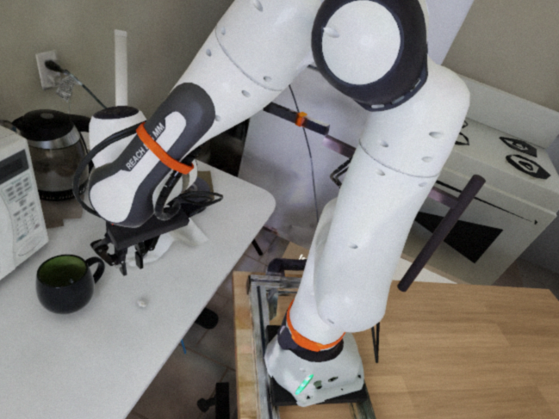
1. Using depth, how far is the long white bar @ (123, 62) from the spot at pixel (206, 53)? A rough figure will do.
roughly 0.8 m
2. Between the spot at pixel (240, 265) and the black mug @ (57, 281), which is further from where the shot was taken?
the spot at pixel (240, 265)
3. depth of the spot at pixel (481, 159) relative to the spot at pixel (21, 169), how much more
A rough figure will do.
roughly 0.9 m
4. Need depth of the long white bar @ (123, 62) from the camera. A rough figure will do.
roughly 1.1 m
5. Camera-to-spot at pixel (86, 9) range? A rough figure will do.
roughly 1.2 m
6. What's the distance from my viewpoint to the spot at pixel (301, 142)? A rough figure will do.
roughly 1.8 m
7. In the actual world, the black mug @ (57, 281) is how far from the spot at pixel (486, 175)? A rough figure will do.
roughly 1.7 m
